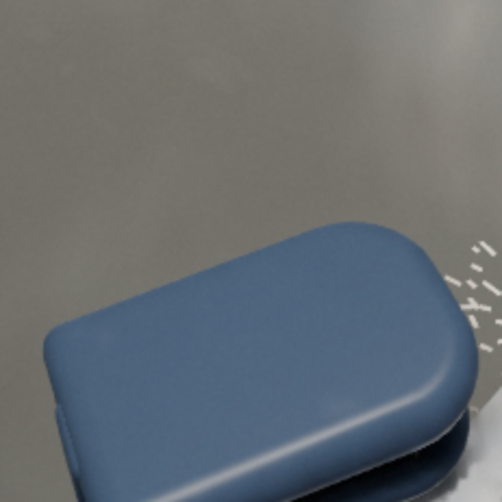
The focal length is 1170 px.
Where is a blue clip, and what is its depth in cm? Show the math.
Pixel: (320, 344)
Opposite edges: (69, 470), (469, 325)
Span in the image = sqrt((469 - 69)^2 + (470 - 325)^2) = 425 px
Real span ≈ 5.9 cm
Distance = focal length * real span / span in the image = 1170 * 5.9 / 425 = 16.2 cm
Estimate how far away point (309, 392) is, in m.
0.159
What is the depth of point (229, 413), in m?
0.158
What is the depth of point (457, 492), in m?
0.173
